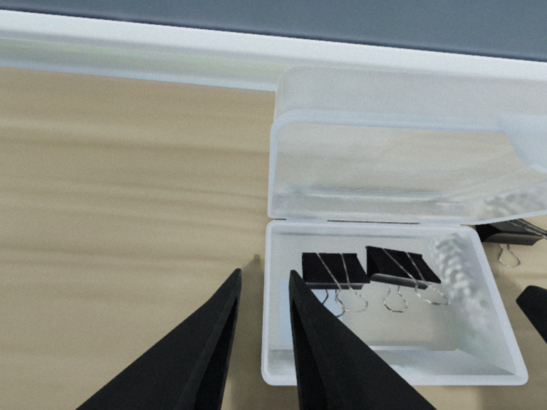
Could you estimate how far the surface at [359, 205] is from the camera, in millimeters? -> 132
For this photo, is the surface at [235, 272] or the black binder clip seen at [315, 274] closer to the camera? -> surface at [235, 272]
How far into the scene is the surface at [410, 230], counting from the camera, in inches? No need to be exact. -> 6
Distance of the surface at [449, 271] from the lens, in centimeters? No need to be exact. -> 15
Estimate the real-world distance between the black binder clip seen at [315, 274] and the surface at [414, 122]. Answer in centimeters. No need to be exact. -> 13
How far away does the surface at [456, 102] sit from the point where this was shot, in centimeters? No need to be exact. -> 4
